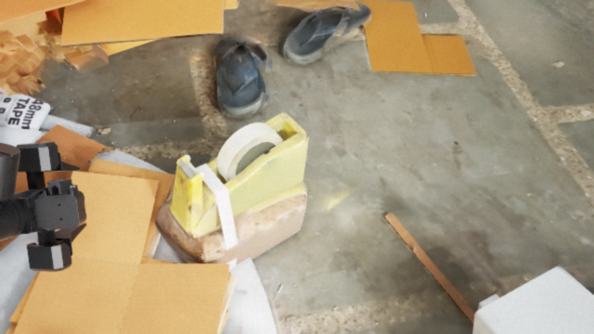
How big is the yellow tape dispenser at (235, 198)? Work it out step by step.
True size: about 27.4 cm
Edges: (161, 234), (305, 165)
Size in the image = sqrt((305 - 161)^2 + (234 - 165)^2) = 160 px
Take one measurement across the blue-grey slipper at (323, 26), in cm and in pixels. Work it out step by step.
True size: about 10.7 cm
Edges: (314, 12), (336, 46)
Size in the image = sqrt((336 - 314)^2 + (46 - 12)^2) = 40 px
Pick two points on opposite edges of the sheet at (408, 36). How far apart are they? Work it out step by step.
True size: about 27.7 cm
Edges: (364, 35), (463, 38)
Size in the image = sqrt((463 - 364)^2 + (38 - 35)^2) = 99 px
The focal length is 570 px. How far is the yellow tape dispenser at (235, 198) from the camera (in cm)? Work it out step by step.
Distance from the camera = focal length * true size / size in the image = 570 * 27.4 / 160 = 97.6 cm
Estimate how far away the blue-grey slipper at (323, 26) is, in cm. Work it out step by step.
Distance from the camera = focal length * true size / size in the image = 570 * 10.7 / 40 = 152.5 cm
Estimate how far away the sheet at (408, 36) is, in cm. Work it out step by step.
Distance from the camera = focal length * true size / size in the image = 570 * 27.7 / 99 = 159.5 cm
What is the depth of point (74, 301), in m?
0.90
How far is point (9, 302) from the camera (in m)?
0.93
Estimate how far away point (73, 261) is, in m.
0.95
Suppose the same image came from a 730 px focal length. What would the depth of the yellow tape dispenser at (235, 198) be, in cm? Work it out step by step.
Distance from the camera = focal length * true size / size in the image = 730 * 27.4 / 160 = 125.0 cm
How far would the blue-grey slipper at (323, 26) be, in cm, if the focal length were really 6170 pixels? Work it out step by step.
Distance from the camera = focal length * true size / size in the image = 6170 * 10.7 / 40 = 1650.5 cm
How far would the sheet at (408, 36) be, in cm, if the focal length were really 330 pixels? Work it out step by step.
Distance from the camera = focal length * true size / size in the image = 330 * 27.7 / 99 = 92.3 cm
